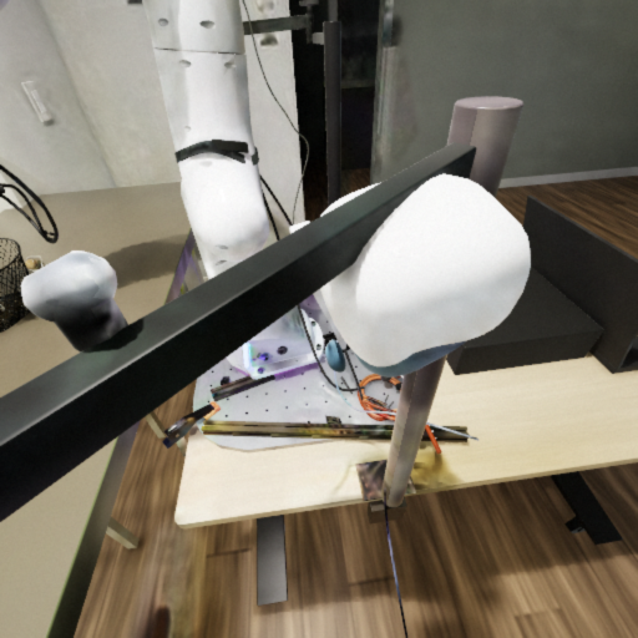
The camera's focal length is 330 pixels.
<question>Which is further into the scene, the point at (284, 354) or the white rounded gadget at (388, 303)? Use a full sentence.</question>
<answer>Between the point at (284, 354) and the white rounded gadget at (388, 303), the object deeper in the scene is the point at (284, 354).</answer>
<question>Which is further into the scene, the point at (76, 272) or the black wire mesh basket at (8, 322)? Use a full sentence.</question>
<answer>Between the point at (76, 272) and the black wire mesh basket at (8, 322), the object deeper in the scene is the black wire mesh basket at (8, 322).</answer>
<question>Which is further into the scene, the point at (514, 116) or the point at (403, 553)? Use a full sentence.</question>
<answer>Between the point at (514, 116) and the point at (403, 553), the object deeper in the scene is the point at (403, 553).</answer>
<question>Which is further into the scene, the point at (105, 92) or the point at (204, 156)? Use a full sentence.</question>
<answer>Between the point at (105, 92) and the point at (204, 156), the object deeper in the scene is the point at (105, 92).</answer>
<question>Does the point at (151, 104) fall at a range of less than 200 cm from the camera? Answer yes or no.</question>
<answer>yes</answer>
